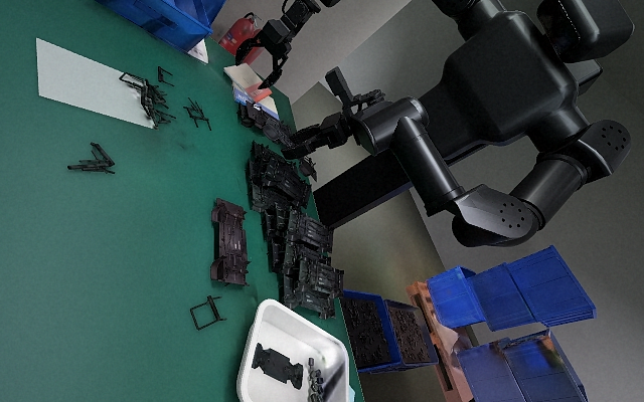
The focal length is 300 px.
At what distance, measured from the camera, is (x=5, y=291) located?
1.118ft

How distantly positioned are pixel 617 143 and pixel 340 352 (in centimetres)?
70.2

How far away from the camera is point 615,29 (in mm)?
529

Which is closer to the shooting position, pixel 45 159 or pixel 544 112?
pixel 45 159

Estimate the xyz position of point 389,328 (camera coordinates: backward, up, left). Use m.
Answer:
(-1.914, -0.825, -0.440)

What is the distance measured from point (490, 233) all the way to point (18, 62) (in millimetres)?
823

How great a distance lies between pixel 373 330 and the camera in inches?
72.10

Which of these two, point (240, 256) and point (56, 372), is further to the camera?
point (240, 256)

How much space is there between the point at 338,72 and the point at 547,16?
0.423 meters

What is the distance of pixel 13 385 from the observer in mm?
312

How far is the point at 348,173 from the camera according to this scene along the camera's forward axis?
1058 millimetres

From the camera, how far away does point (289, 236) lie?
719 mm

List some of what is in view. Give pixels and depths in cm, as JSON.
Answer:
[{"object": "toy car chassis", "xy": [272, 133], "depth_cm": 71.8}, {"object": "white card", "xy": [57, 70], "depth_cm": 51.9}, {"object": "white tub", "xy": [287, 329], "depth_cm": 61.9}]

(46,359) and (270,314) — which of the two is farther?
(270,314)

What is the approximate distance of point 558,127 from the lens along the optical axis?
620mm

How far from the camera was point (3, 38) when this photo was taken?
0.476 metres

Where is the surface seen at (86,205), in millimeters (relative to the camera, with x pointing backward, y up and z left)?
(-451, -7, 361)

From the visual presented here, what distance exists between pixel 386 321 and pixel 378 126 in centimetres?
169.6
